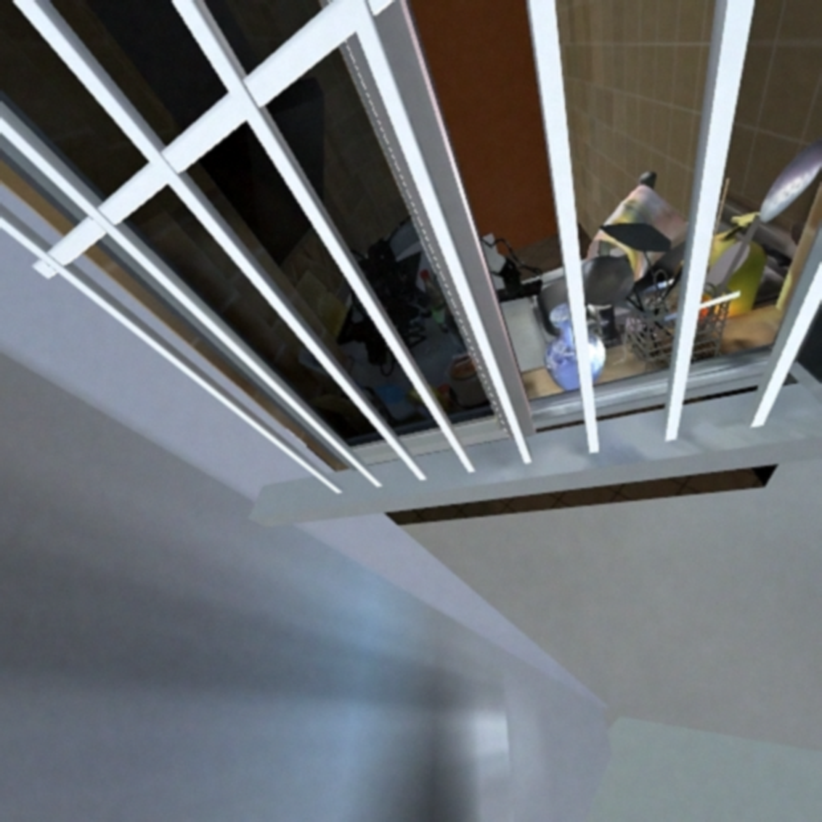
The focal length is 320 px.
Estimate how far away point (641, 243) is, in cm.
55.1
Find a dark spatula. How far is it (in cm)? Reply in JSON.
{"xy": [642, 241], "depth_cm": 54.4}
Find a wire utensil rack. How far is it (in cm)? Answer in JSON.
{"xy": [662, 317], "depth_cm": 60.8}
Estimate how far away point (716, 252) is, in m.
0.674
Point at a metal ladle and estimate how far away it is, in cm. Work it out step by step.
Position in the image: (615, 276)
Edge pixels: (613, 304), (623, 260)
Size in the image = √((623 − 613)² + (304 − 260)²) = 45 px
Real size ≈ 7.3 cm
Distance = focal length × real size / size in the image = 320 × 7.3 / 45 = 51.9 cm
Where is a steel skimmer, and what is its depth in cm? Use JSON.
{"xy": [800, 179], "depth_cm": 45.4}
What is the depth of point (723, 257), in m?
0.593
